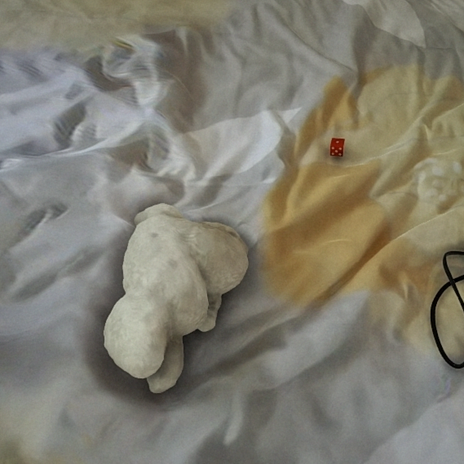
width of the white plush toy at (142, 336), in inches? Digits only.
3.3
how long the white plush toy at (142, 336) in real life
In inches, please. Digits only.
5.6
